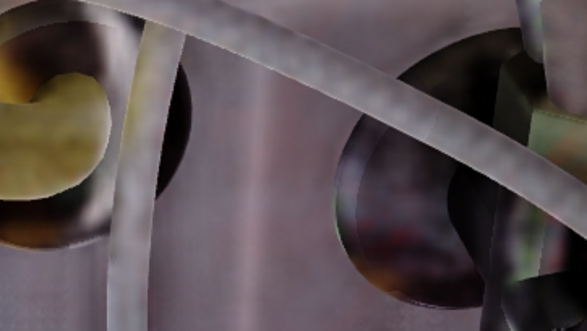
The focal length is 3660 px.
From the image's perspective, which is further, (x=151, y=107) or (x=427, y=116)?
(x=151, y=107)

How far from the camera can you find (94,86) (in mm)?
560

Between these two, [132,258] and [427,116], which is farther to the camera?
[132,258]

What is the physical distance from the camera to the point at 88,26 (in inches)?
22.09

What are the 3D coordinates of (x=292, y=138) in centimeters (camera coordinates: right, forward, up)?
(0.0, 59.0, 0.4)

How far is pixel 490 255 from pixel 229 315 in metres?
0.053

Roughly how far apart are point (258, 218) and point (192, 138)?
0.067 ft

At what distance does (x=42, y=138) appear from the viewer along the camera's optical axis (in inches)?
21.26

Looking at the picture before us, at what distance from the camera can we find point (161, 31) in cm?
55.4

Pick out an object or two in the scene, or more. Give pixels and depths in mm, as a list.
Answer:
- grey hose (582, 42): 537 mm

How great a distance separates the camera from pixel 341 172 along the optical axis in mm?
593

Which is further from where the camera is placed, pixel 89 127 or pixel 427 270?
pixel 427 270

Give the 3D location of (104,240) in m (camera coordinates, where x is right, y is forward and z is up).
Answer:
(-0.030, 0.590, -0.012)

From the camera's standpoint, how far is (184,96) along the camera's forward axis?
1.883 feet

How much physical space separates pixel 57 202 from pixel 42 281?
0.078 feet

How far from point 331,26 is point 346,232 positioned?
37 mm

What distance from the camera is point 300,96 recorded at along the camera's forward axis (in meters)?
0.586

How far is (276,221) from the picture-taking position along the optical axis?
0.597 m
